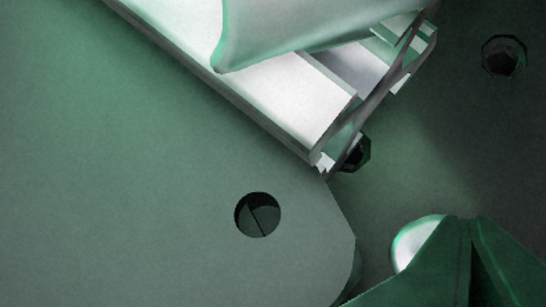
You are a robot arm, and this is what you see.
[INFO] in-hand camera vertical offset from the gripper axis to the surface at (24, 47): 1 in up.
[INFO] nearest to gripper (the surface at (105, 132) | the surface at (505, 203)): The surface at (505, 203).
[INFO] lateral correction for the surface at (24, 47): Left.
